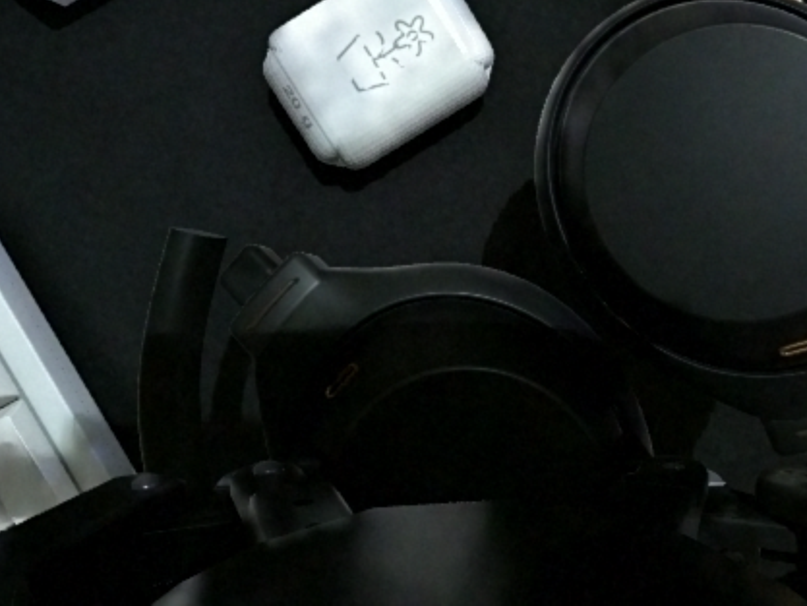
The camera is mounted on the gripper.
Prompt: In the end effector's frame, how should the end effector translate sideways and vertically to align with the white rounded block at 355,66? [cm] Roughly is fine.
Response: left 4 centimeters and up 10 centimeters

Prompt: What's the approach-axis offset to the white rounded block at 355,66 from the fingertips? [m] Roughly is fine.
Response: about 0.05 meters

